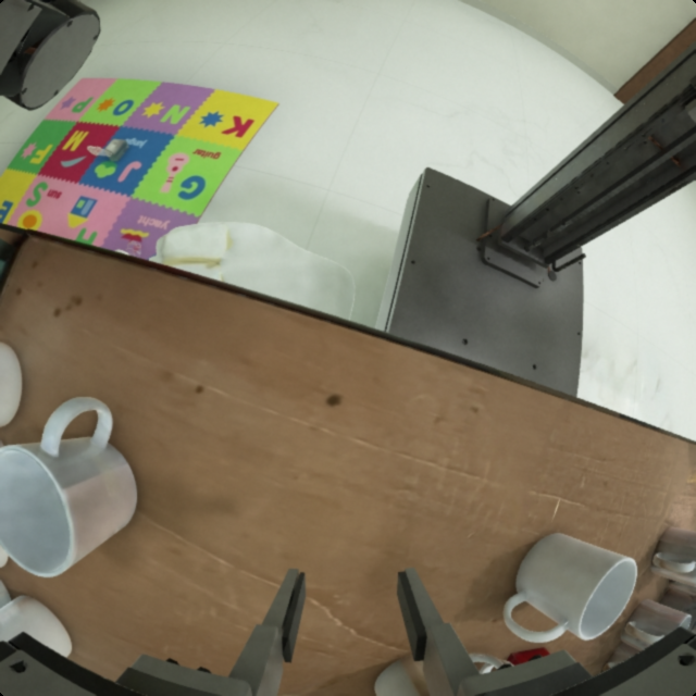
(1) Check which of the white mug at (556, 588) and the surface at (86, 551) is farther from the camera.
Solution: the white mug at (556, 588)
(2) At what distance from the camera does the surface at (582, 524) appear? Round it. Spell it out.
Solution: eleven inches
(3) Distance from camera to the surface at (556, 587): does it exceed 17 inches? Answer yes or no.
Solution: no
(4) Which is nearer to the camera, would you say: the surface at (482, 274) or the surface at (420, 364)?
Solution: the surface at (420, 364)
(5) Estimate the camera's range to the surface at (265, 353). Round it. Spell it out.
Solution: ten inches
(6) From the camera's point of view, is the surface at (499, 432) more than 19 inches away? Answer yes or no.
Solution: no
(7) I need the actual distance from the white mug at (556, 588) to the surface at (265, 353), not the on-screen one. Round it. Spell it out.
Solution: thirteen inches
